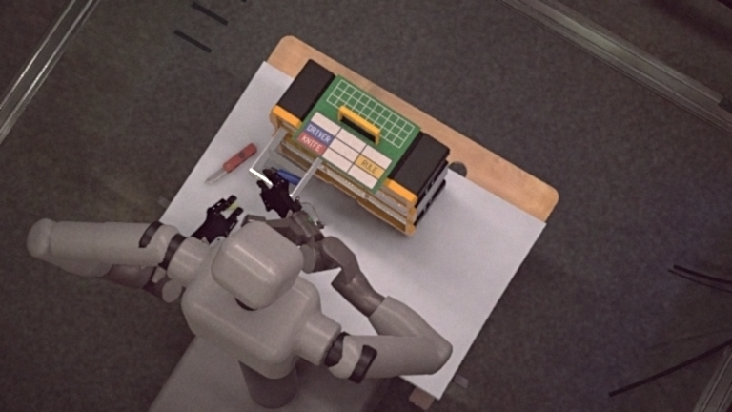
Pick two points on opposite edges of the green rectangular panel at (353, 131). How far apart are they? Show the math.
Actual size ≈ 23.0 cm
Endpoints: (314, 106), (397, 161)
Size in the image = √((397 - 314)² + (161 - 106)²) = 100 px
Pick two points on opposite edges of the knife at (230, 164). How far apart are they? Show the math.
Actual size ≈ 14.7 cm
Endpoints: (207, 182), (255, 146)
Size in the image = √((255 - 207)² + (182 - 146)²) = 60 px
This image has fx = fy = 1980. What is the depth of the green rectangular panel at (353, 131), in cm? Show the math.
Depth = focal length · actual size / size in the image = 1980 · 23.0 / 100 = 455.4 cm
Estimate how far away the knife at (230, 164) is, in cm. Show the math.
Depth = focal length · actual size / size in the image = 1980 · 14.7 / 60 = 485.1 cm
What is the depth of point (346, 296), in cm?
436.7
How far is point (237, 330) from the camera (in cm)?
409.3
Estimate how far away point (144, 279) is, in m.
4.499
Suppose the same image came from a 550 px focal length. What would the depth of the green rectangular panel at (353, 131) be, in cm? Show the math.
Depth = focal length · actual size / size in the image = 550 · 23.0 / 100 = 126.5 cm
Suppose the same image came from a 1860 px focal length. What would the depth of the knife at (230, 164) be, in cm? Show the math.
Depth = focal length · actual size / size in the image = 1860 · 14.7 / 60 = 455.7 cm
